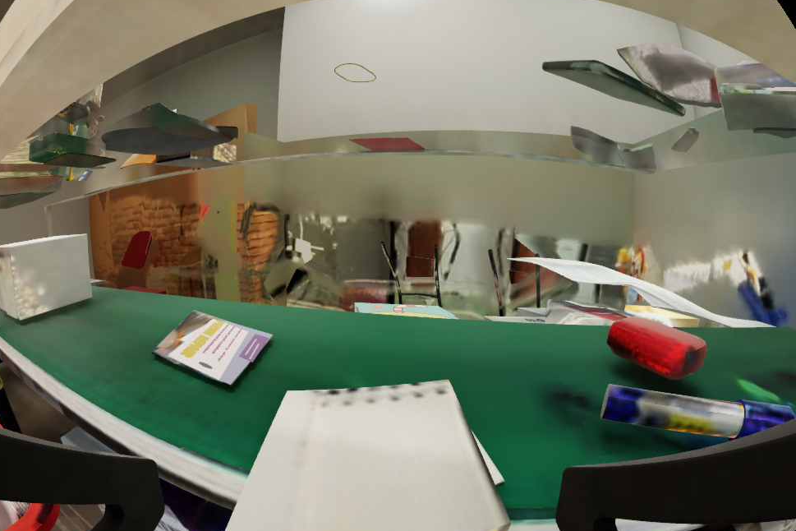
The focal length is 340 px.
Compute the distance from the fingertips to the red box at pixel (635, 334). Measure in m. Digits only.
0.147
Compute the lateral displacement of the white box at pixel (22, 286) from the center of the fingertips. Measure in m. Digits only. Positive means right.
-0.302
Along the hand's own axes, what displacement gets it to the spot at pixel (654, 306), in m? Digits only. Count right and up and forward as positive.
(0.212, 0.044, 0.130)
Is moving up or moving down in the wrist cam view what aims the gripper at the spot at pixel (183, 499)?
down
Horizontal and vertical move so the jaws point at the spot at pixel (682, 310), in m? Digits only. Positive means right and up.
(0.245, 0.040)
